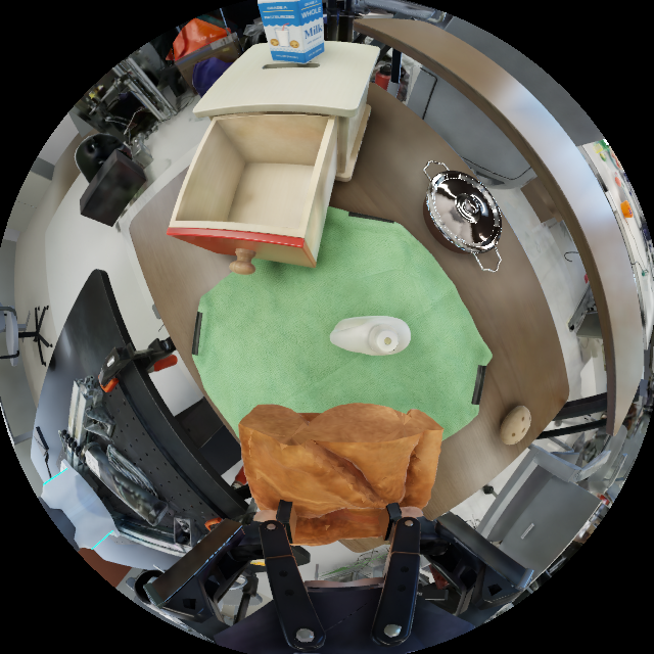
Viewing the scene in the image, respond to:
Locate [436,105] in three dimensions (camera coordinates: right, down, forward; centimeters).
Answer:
(28.3, -57.1, 35.2)

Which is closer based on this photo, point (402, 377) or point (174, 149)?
point (402, 377)

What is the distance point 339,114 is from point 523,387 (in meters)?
0.371

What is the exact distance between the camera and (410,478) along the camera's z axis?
3.90 inches

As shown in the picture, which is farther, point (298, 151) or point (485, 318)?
point (485, 318)

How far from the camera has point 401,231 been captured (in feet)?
0.716

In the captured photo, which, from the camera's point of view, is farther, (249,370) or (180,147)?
(180,147)

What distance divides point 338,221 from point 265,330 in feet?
0.441

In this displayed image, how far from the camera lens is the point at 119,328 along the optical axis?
0.233 m

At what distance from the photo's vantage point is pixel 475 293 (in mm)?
227

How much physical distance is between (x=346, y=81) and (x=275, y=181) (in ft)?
0.434

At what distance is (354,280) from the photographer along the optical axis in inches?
8.84

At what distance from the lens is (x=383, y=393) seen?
0.750 feet

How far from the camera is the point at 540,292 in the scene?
0.736ft

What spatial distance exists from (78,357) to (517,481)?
1235 mm

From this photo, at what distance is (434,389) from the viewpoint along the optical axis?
22.9 centimetres

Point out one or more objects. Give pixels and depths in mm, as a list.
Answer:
- spotted potato (517, 422): 203 mm
- wooden box (332, 75): 113 mm
- white detergent bottle (390, 336): 132 mm
- silver pot lid (460, 193): 192 mm

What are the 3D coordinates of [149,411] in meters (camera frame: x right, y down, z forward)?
(-0.240, 0.114, 0.235)
